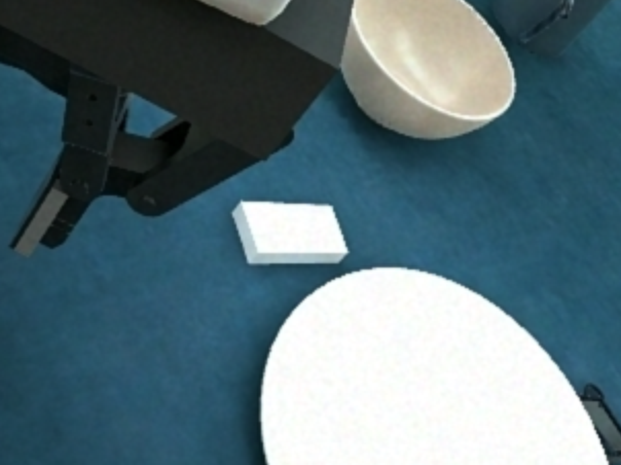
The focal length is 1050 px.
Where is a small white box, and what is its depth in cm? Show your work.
Position in the image: (290, 241)
Endpoints: (289, 203), (289, 263)
Size in pixels = 263 - 203 = 60 px
True size ≈ 3.3 cm
Distance = focal length * true size / size in pixels = 1050 * 3.3 / 60 = 57.8 cm
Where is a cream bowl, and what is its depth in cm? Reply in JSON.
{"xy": [406, 58], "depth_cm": 69.4}
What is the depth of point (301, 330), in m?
0.510
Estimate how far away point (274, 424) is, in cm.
47.0
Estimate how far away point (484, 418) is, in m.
0.553
